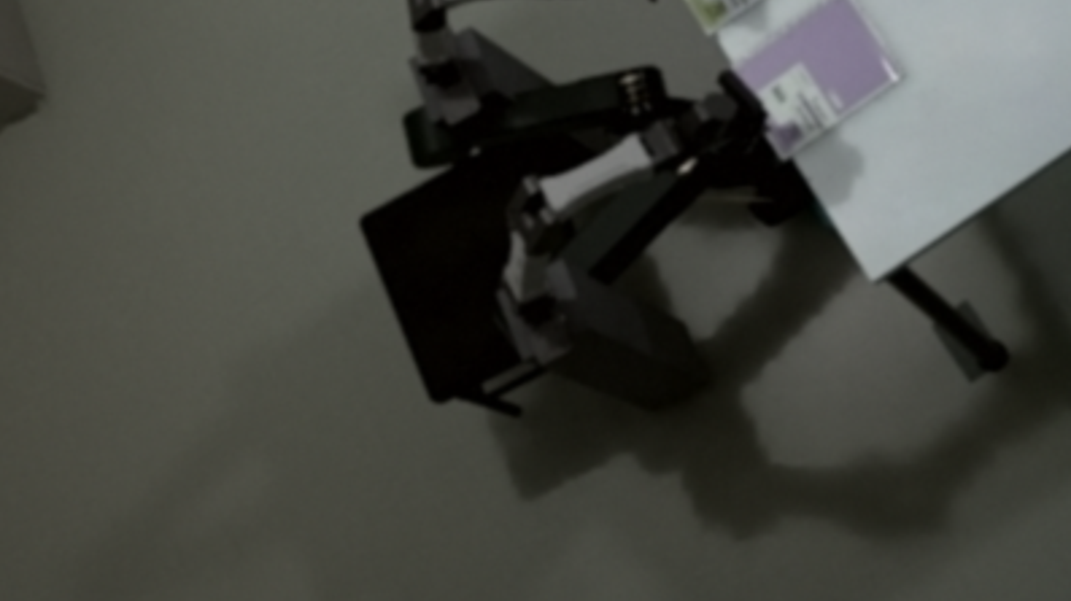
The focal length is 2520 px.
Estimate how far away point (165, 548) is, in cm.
548.2
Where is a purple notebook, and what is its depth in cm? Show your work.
Pixel: (829, 39)
Opposite edges: (781, 27), (846, 118)
Size in pixels = √((846 - 781)² + (118 - 27)²) = 112 px
Actual size ≈ 20.8 cm
Depth = focal length · actual size / size in pixels = 2520 · 20.8 / 112 = 468.0 cm
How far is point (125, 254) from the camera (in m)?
5.702
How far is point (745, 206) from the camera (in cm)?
520.2
